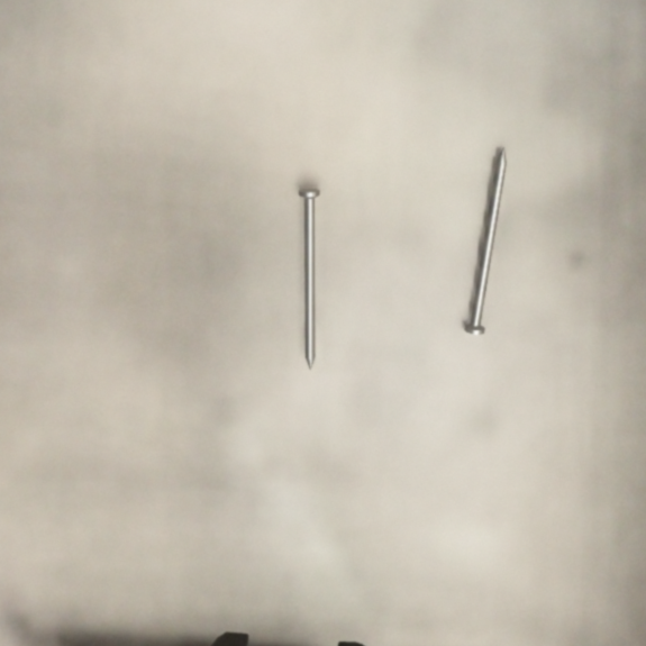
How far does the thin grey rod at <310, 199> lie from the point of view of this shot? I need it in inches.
6.5 inches.
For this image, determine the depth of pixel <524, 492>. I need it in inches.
7.3 inches.
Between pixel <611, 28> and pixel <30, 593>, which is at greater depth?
Pixel <30, 593>.
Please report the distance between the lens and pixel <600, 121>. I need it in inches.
6.4 inches.
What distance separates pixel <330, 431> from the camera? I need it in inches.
7.1 inches.
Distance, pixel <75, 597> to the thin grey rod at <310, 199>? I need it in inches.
3.6 inches.
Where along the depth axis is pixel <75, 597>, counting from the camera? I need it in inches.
7.6 inches.
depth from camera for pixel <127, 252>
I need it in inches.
6.7 inches.
